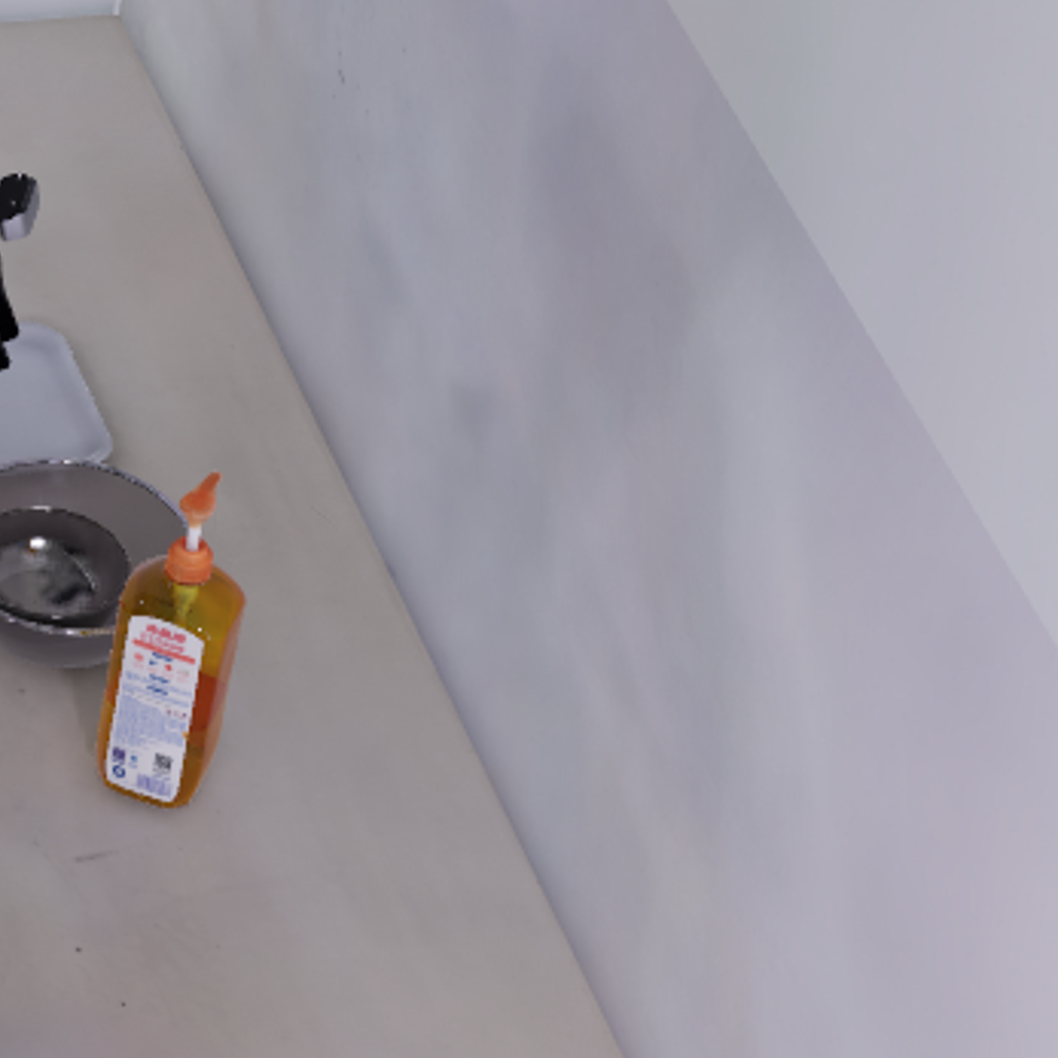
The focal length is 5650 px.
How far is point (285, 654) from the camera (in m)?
4.686
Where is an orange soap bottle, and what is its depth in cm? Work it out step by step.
Location: (190, 638)
Edges: (116, 625), (237, 649)
Size in the image = √((237 − 116)² + (649 − 625)²) = 123 px
Physical size ≈ 9.8 cm
Depth = focal length × physical size ÷ size in the image = 5650 × 9.8 ÷ 123 = 450.2 cm
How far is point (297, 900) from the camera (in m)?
4.459
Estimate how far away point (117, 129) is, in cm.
521.8
